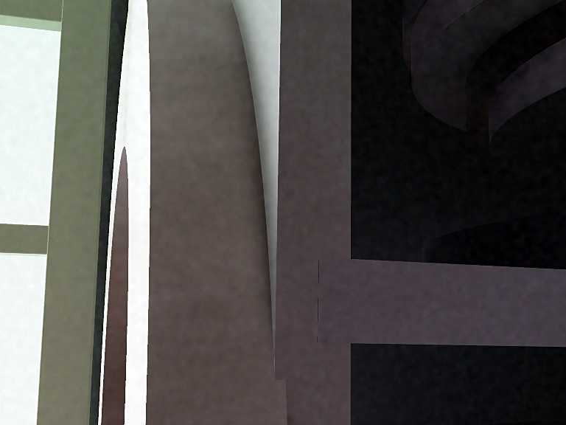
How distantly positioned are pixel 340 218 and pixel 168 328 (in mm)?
43

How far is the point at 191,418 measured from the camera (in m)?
0.143

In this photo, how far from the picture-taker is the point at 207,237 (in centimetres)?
15.9

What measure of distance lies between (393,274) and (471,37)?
226 mm

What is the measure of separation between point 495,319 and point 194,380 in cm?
6.8

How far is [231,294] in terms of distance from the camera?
0.154 meters

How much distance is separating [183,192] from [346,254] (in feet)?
0.126

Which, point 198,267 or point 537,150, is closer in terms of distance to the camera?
point 198,267

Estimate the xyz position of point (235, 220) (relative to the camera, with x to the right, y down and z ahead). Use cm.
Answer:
(-1.0, 0.2, 16.2)

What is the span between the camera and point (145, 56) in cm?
20.2

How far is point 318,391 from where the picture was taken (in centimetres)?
15.2

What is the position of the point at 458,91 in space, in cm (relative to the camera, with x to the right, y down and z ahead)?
(10.3, -7.2, 43.3)

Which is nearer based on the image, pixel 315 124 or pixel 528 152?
pixel 315 124

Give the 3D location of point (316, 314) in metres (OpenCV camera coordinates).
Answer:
(0.007, 0.021, 0.154)

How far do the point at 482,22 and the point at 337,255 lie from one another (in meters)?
0.216

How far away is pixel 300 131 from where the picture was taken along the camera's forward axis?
0.520 feet

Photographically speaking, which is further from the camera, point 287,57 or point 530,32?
point 530,32

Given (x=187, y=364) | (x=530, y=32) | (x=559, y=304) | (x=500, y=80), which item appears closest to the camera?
(x=187, y=364)

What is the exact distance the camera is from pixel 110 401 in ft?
1.473

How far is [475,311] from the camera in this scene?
0.535 ft

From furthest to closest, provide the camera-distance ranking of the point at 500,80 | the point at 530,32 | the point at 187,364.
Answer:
the point at 500,80 > the point at 530,32 > the point at 187,364

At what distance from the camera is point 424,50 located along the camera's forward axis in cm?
36.9
